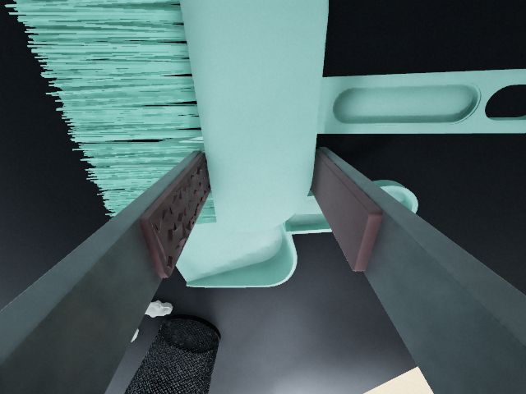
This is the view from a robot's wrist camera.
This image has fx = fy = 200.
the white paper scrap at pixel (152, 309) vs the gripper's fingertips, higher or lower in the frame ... lower
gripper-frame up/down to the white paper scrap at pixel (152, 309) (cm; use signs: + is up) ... -20
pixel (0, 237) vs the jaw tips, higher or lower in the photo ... lower
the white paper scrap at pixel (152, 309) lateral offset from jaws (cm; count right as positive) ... -13
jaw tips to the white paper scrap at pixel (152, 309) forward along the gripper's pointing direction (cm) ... 6
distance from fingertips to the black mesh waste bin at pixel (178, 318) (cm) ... 25
